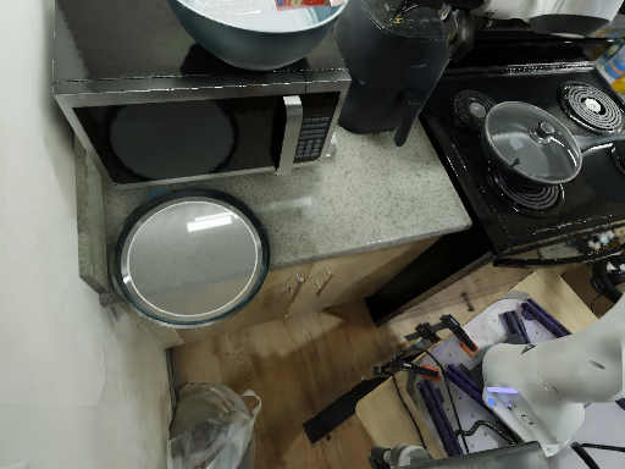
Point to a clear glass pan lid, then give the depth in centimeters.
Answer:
(531, 130), 89.0 centimeters

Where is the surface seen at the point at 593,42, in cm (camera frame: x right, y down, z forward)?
(92.4, -63.1, 116.3)

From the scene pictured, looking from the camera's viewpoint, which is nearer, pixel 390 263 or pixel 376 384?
pixel 390 263

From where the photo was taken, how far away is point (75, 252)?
0.585 metres

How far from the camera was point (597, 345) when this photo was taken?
22.03 inches

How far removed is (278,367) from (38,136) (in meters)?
1.219

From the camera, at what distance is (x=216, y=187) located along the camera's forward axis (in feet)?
2.685

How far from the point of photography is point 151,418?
921mm

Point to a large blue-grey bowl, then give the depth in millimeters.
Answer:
(264, 48), 502 millimeters

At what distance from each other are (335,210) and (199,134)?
13.86 inches

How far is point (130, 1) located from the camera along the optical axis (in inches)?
24.78

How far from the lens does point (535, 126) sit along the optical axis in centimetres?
89.9

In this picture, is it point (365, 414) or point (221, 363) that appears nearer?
point (365, 414)

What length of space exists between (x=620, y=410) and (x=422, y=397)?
49.1cm

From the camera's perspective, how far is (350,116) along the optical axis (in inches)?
36.41

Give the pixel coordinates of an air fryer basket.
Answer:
(372, 108)

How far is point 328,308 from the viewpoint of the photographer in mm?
1638

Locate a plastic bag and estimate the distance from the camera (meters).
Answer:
(209, 412), 1.026 meters

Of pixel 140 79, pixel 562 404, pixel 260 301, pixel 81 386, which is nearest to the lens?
pixel 81 386

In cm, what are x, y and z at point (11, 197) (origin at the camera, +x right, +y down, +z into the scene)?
(-35.1, -4.3, 41.3)

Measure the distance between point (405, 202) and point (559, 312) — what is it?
49.3 centimetres

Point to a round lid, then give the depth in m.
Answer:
(210,249), 0.748 m
